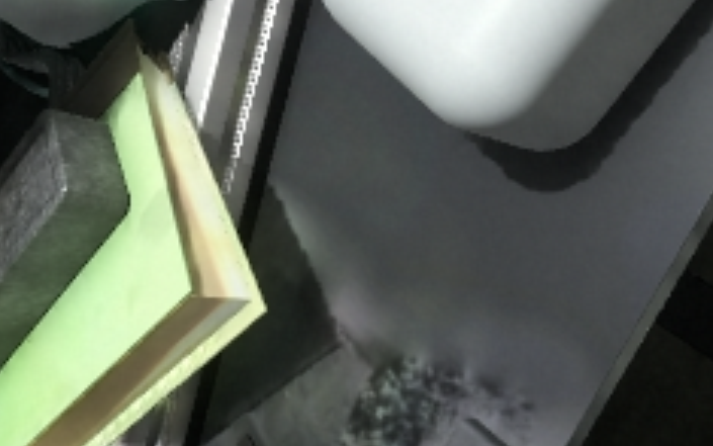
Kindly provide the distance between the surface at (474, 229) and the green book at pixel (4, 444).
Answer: About 8.6 inches.
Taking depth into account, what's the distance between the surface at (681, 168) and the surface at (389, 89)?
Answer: About 5.4 inches.
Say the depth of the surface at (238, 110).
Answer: About 18.0 inches.
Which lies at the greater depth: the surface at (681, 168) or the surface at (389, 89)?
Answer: The surface at (389, 89).
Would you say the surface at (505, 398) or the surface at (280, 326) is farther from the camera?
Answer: The surface at (280, 326).
